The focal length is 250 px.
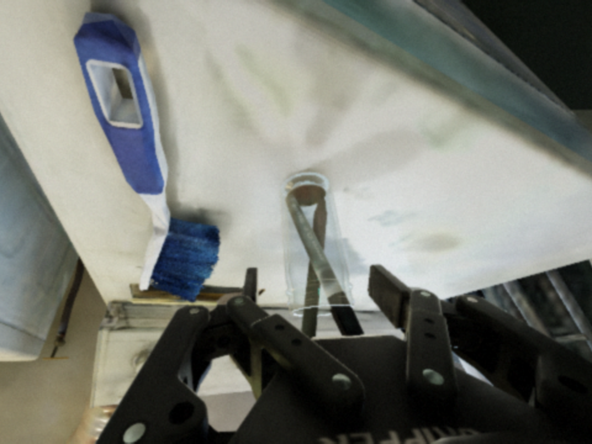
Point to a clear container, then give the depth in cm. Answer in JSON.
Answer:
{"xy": [307, 193], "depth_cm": 18.4}

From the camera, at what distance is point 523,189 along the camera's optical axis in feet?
0.801

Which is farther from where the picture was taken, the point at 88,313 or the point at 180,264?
the point at 88,313

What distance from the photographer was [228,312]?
0.104 m

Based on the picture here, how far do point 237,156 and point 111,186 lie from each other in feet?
0.340

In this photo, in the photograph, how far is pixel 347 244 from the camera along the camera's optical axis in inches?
12.96

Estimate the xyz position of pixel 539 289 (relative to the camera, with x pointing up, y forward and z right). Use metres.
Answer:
(-0.195, 0.766, 0.700)

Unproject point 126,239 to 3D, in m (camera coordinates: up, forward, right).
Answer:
(-0.019, 0.254, -0.183)

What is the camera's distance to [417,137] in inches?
6.87

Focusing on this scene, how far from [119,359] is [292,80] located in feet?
1.782

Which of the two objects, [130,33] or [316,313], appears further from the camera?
[316,313]

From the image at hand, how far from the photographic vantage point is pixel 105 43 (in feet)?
0.308

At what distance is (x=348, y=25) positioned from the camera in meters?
0.129

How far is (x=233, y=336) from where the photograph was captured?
0.104m

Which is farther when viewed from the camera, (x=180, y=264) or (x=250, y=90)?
(x=180, y=264)

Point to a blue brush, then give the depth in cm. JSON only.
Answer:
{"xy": [132, 142], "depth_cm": 12.9}

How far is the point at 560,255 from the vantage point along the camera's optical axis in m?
0.426

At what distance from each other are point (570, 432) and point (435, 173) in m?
0.175

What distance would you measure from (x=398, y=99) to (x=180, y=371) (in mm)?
167
